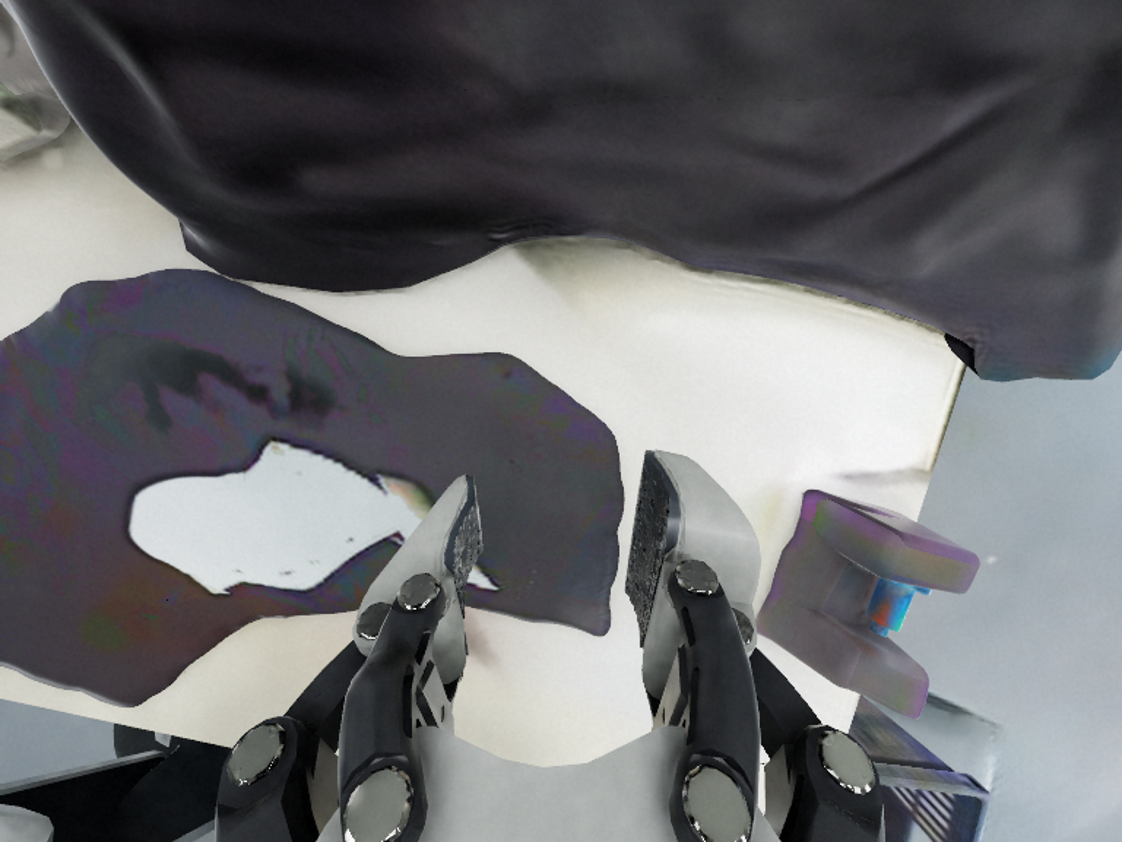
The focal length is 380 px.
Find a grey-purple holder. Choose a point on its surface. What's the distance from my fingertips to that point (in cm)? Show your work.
Where the fingertips would meet: pixel (557, 482), depth ≈ 13.1 cm
Grey-purple holder: pixel (867, 559), depth ≈ 24.1 cm
Forward = object depth − fingertip depth = 24.1 − 13.1 = 11.0 cm
Right of the fingertips ≈ 19.4 cm
Down from the fingertips ≈ 6.6 cm
Total distance = √(forward² + right² + down²) = √(11.0² + 19.4² + 6.6²) = 23.3 cm
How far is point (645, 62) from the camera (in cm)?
13.6
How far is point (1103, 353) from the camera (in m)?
0.267
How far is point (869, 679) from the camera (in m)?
0.237
